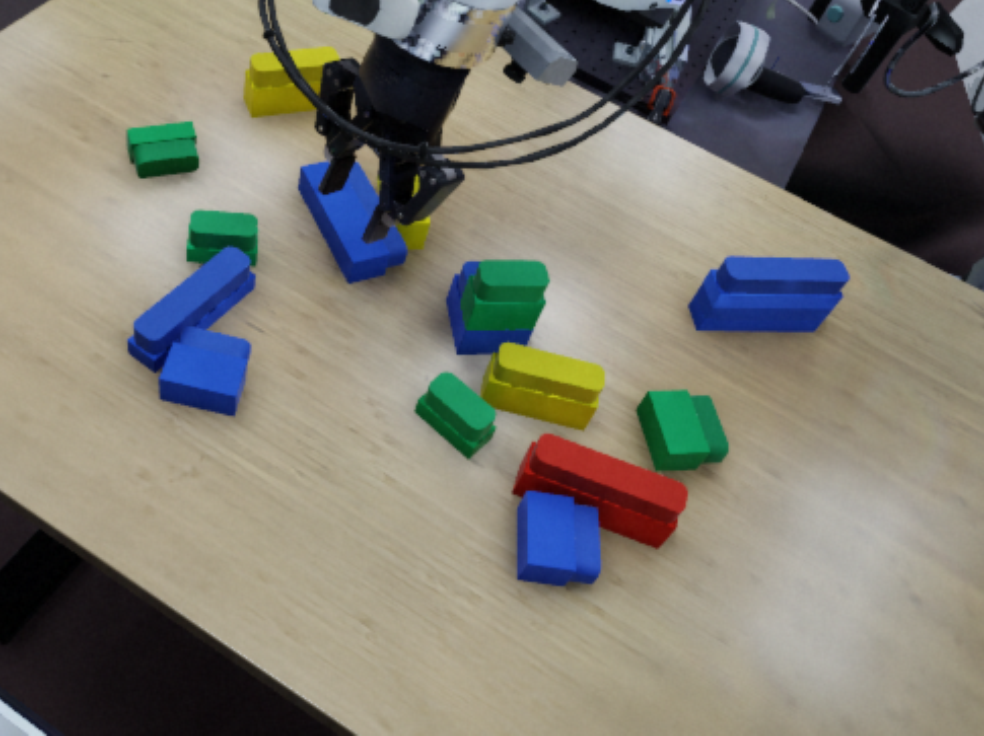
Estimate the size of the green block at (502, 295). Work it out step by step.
Actual size ≈ 7.0 cm
Opposite edges: (462, 295), (543, 295)
Apparent size = 543 − 462 = 81 px
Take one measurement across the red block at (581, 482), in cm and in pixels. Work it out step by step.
Actual size ≈ 12.8 cm
Opposite edges: (521, 460), (677, 518)
Apparent size = √((677 − 521)² + (518 − 460)²) = 166 px
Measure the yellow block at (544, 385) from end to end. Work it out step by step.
Actual size ≈ 9.7 cm
Opposite edges: (485, 371), (598, 399)
Apparent size = √((598 − 485)² + (399 − 371)²) = 116 px
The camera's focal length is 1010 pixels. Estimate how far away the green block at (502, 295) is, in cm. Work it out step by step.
Depth = focal length × actual size / apparent size = 1010 × 7.0 / 81 = 87.3 cm
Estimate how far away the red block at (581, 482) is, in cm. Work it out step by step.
Depth = focal length × actual size / apparent size = 1010 × 12.8 / 166 = 77.9 cm
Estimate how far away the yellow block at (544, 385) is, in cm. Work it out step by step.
Depth = focal length × actual size / apparent size = 1010 × 9.7 / 116 = 84.5 cm
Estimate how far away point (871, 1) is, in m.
1.30
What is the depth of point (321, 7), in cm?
64.5
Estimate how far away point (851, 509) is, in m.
0.88
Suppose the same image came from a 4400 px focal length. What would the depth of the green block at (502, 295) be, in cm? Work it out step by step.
Depth = focal length × actual size / apparent size = 4400 × 7.0 / 81 = 380.2 cm
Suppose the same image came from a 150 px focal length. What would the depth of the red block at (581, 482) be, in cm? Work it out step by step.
Depth = focal length × actual size / apparent size = 150 × 12.8 / 166 = 11.6 cm
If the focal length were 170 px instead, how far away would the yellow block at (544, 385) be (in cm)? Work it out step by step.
Depth = focal length × actual size / apparent size = 170 × 9.7 / 116 = 14.2 cm
